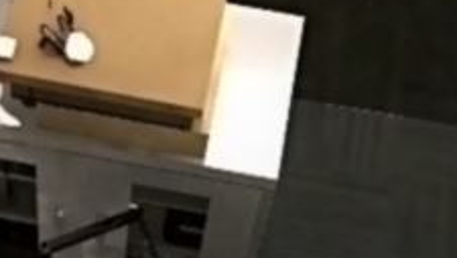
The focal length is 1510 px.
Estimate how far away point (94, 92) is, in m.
3.299
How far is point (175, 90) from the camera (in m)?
3.291
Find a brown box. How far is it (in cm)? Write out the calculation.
Position in the image: (157, 66)
Endpoints: (8, 12), (215, 52)
Span in the image = sqrt((215 - 8)^2 + (52 - 12)^2) = 211 px
Real span ≈ 46.8 cm
Depth = focal length * real span / span in the image = 1510 * 46.8 / 211 = 334.9 cm
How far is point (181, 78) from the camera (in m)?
3.304
